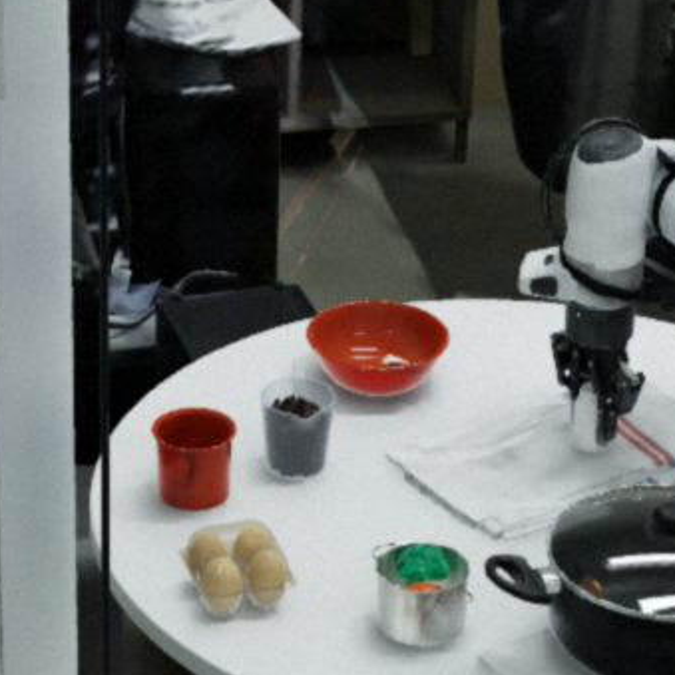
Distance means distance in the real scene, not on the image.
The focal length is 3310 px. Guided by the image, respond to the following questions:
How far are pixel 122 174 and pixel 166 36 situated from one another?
0.279 meters

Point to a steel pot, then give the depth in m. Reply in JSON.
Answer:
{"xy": [401, 616], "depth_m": 3.284}

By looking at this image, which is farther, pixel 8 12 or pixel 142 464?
pixel 142 464

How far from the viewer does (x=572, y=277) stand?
3.500 meters

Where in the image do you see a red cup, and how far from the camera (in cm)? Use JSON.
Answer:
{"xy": [204, 464], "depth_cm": 347.9}

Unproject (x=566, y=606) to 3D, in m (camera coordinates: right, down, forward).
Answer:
(0.222, 0.261, 3.221)

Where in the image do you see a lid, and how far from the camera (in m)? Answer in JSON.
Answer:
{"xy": [650, 542], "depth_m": 3.228}

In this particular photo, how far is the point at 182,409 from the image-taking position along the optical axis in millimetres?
3537

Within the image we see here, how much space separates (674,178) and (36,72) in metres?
1.741

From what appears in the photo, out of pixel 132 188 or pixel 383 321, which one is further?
pixel 132 188

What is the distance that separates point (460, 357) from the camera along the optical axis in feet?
12.535

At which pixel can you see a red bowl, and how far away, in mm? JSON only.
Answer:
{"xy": [385, 325], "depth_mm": 3817}

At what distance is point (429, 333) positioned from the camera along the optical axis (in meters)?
3.789

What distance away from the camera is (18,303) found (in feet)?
6.170

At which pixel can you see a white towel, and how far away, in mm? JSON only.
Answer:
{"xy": [518, 522], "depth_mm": 3497}

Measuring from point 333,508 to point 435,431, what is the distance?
0.203m

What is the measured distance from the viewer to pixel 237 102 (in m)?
4.935

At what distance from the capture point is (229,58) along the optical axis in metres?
5.017

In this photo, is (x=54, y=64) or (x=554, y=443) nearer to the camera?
(x=54, y=64)

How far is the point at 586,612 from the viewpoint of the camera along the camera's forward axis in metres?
3.197

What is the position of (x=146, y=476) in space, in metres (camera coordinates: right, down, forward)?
(-0.206, 0.150, 3.568)

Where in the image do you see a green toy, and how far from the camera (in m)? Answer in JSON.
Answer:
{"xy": [425, 566], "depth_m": 3.302}

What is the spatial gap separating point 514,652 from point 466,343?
0.646 meters
